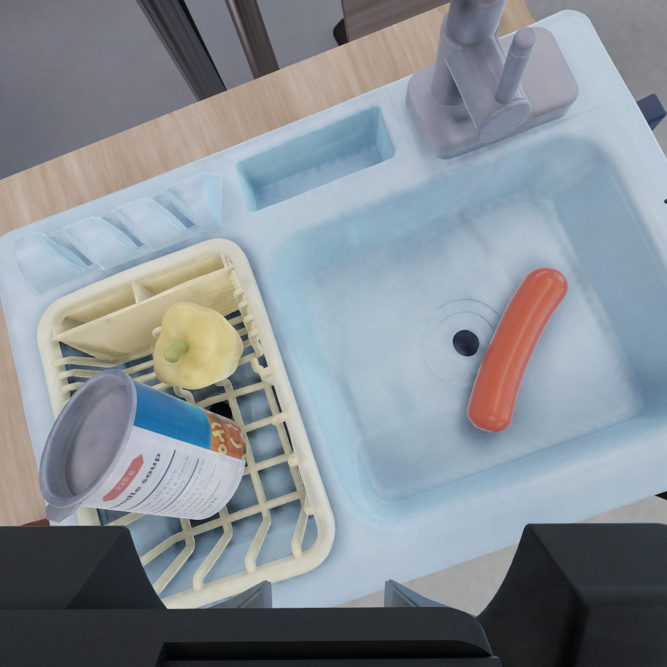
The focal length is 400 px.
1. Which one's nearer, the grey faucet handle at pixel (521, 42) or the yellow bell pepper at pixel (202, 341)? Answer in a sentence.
Depth-wise, of the grey faucet handle at pixel (521, 42) and the yellow bell pepper at pixel (202, 341), the nearer is the grey faucet handle.
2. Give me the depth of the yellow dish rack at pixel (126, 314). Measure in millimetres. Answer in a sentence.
From the look of it, the yellow dish rack at pixel (126, 314) is 231 millimetres from the camera.
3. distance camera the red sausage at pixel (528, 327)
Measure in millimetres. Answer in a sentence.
The image puts the red sausage at pixel (528, 327) at a depth of 242 millimetres.
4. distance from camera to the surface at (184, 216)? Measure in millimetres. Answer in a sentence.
The surface at (184, 216) is at a depth of 239 millimetres.
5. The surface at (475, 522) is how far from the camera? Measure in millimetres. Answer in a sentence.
The surface at (475, 522) lies at roughly 204 millimetres from the camera.
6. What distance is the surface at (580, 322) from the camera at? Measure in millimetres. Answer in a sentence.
Measured from the camera, the surface at (580, 322) is 266 millimetres away.
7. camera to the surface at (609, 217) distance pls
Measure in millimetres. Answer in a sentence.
From the viewpoint of this photo, the surface at (609, 217) is 236 millimetres away.
